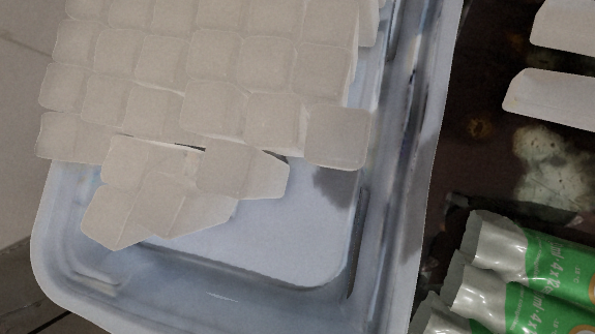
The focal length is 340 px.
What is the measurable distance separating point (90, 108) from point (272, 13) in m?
0.168

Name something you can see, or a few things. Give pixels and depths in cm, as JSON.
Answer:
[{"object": "ice bar", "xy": [285, 132], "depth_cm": 24.3}]

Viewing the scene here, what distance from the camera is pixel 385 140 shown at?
0.338 m

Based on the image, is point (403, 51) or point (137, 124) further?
point (403, 51)

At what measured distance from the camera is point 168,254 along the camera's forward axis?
383mm

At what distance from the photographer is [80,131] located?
0.273m

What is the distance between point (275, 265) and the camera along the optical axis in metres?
0.367

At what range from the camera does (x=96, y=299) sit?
0.310 m

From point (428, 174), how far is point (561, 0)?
0.688ft

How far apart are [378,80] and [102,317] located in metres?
0.343

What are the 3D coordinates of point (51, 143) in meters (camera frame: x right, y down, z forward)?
(-0.209, -0.021, 0.272)

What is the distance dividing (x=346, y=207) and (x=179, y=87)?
0.201 metres

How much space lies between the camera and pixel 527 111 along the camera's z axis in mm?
330

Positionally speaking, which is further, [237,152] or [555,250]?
[555,250]

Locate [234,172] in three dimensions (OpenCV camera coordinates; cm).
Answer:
(-4.8, 0.2, 25.1)

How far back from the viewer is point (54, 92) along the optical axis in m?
0.271

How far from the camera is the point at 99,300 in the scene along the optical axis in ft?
1.016

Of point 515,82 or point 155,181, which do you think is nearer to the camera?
point 155,181
